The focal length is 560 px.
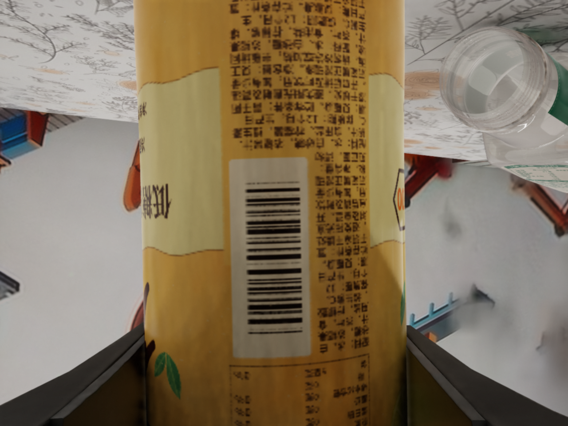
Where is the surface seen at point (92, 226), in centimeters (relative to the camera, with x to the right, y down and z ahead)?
(-24.5, 1.7, 72.0)

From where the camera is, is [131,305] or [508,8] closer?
[508,8]

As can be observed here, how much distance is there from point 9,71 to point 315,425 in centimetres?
40.9

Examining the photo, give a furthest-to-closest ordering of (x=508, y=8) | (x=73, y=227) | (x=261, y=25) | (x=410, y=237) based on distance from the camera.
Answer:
(x=410, y=237), (x=73, y=227), (x=508, y=8), (x=261, y=25)

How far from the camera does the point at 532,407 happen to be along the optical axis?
0.294 feet

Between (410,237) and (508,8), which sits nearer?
(508,8)

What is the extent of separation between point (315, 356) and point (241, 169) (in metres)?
0.039

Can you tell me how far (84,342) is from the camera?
0.723m

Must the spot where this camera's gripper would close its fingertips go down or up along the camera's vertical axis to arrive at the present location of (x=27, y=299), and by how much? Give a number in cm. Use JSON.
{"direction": "down", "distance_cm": 8.2}

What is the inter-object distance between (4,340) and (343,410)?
70.3 cm

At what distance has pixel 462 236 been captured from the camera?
2.734 feet

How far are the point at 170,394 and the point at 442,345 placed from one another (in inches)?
30.65

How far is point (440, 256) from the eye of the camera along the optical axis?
82.7 centimetres

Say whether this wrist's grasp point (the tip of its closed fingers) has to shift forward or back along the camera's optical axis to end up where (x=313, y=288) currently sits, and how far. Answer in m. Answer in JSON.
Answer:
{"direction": "back", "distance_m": 0.037}

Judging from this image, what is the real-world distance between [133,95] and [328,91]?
1.325 feet

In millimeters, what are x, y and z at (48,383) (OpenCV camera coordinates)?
(-43, 31, 103)

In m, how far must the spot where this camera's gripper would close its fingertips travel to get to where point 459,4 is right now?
0.150

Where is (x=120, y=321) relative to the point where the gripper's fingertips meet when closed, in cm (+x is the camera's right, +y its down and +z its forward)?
(-21.1, 11.5, 58.6)

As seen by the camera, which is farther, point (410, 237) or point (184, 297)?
point (410, 237)

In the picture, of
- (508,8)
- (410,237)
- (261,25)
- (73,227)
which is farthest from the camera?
(410,237)

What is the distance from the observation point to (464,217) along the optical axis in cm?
83.3

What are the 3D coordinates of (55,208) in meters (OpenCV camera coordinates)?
(-0.289, -0.005, 0.709)

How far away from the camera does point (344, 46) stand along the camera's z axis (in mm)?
109

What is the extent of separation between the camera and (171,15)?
11.1 centimetres

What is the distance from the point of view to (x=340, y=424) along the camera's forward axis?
4.34 inches

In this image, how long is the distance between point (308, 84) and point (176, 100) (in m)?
0.027

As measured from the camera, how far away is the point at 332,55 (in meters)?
0.108
